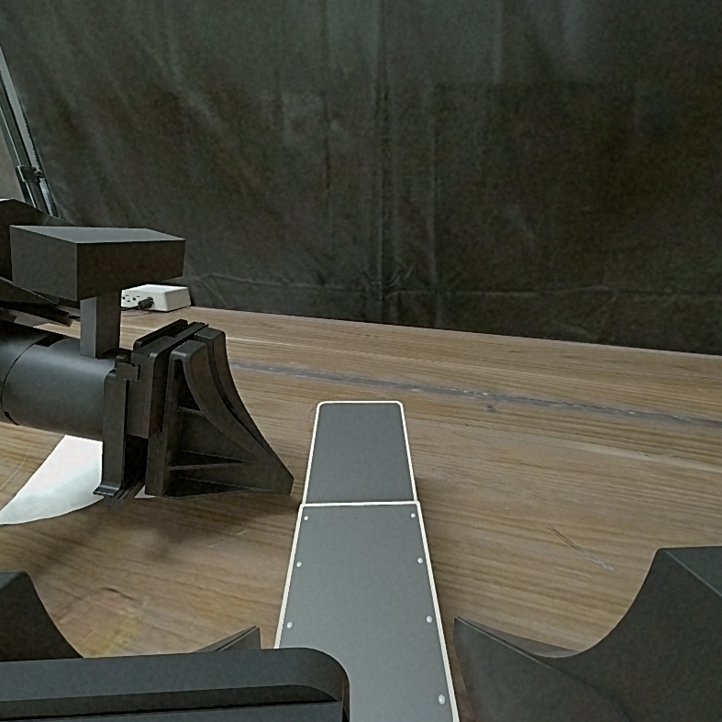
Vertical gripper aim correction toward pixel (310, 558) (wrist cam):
Up.
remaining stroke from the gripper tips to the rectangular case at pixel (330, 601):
0.7 centimeters.
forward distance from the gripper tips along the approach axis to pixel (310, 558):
2.4 centimeters.
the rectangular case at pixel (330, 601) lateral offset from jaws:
1.1 centimeters to the left.
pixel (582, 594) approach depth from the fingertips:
5.4 centimeters.
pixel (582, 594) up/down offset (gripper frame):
4.7 centimeters down.
